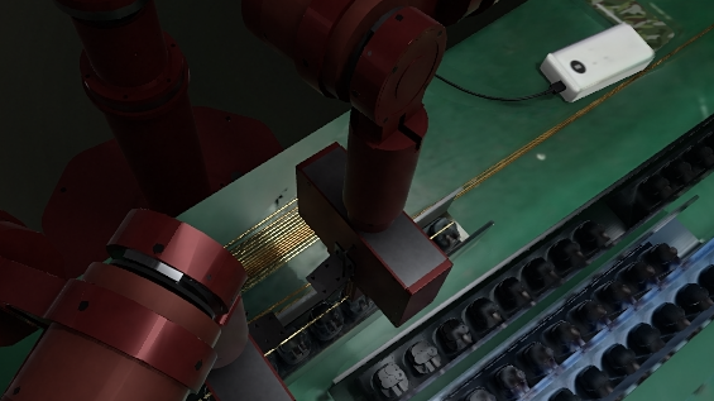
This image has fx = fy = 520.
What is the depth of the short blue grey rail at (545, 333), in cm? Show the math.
Physical size ≈ 6.1 cm
Opposite edges: (533, 317), (568, 362)
Size in the image = √((568 − 533)² + (362 − 317)²) = 57 px
Distance = focal length × physical size ÷ size in the image = 520 × 6.1 ÷ 57 = 55.6 cm
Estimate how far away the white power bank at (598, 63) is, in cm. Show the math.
Physical size ≈ 7.8 cm
Opposite edges: (586, 36), (608, 85)
Size in the image = √((608 − 586)² + (85 − 36)²) = 54 px
Distance = focal length × physical size ÷ size in the image = 520 × 7.8 ÷ 54 = 75.1 cm
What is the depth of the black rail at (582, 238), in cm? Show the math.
Physical size ≈ 5.8 cm
Opposite edges: (567, 216), (597, 259)
Size in the image = √((597 − 567)² + (259 − 216)²) = 52 px
Distance = focal length × physical size ÷ size in the image = 520 × 5.8 ÷ 52 = 58.0 cm
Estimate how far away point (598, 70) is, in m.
0.73
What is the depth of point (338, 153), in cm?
42.6
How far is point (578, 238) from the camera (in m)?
0.60
